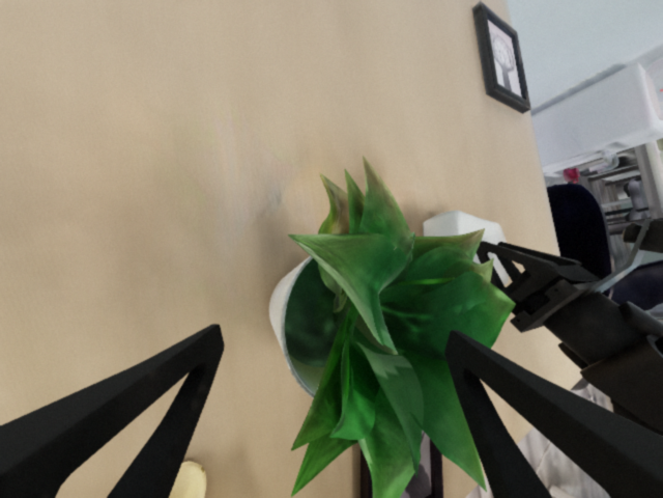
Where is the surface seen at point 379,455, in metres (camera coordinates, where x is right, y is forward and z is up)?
(0.023, 0.113, -0.100)

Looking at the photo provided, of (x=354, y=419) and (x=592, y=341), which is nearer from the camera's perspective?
(x=354, y=419)

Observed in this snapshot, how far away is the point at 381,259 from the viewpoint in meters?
0.125

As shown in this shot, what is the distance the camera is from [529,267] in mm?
235

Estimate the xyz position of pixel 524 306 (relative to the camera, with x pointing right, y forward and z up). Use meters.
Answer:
(0.205, 0.249, -0.061)

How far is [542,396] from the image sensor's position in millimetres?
58

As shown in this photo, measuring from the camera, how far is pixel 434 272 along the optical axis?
0.161m

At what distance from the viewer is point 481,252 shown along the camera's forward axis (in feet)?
0.959

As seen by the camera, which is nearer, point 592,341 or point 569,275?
point 592,341

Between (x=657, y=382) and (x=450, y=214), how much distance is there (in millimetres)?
215

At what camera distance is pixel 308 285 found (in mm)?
184

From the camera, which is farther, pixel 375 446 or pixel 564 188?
pixel 564 188

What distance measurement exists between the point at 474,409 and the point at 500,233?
0.327m

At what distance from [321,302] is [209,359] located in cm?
9.5

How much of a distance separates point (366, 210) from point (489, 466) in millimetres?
112

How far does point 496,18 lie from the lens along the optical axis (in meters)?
0.529

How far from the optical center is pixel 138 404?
0.061m
